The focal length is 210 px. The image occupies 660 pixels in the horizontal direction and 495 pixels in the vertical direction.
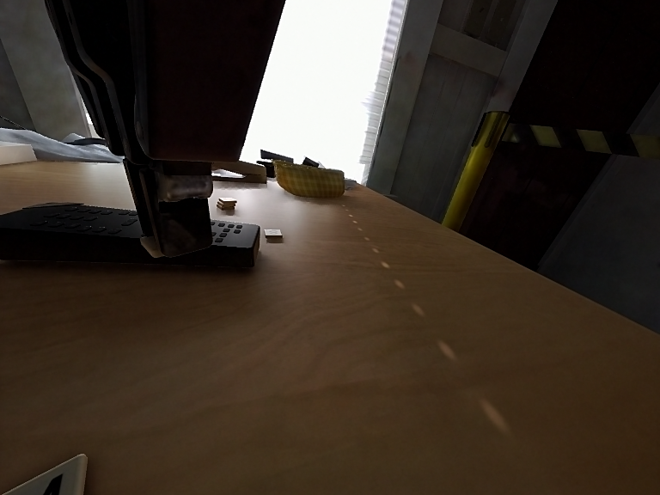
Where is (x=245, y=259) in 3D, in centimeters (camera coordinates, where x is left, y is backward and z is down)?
(6.6, -16.2, 1.0)

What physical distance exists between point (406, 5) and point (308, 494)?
104.8 centimetres

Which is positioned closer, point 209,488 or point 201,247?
point 209,488

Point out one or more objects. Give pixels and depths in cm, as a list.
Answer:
- yellow checkered pouch [301,186]: 43.6 cm
- white book [25,154]: 36.0 cm
- stapler [249,174]: 48.1 cm

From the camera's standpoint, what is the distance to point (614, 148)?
54.7cm

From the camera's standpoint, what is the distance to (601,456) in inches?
3.49

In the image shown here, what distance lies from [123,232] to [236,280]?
3.21 inches

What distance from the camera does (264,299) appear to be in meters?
0.14

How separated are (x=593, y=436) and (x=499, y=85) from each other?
115.8 cm

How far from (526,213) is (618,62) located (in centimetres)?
71.0

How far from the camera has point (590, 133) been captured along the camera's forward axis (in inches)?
21.95

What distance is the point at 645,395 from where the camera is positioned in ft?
0.39

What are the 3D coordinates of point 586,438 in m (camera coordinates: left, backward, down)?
(-0.116, -0.094, 0.086)

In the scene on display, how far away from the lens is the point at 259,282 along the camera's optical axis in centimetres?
16.0

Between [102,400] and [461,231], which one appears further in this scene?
[461,231]

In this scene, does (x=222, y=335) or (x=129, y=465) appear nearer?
(x=129, y=465)

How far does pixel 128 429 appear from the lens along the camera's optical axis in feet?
0.24

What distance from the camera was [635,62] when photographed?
0.96m
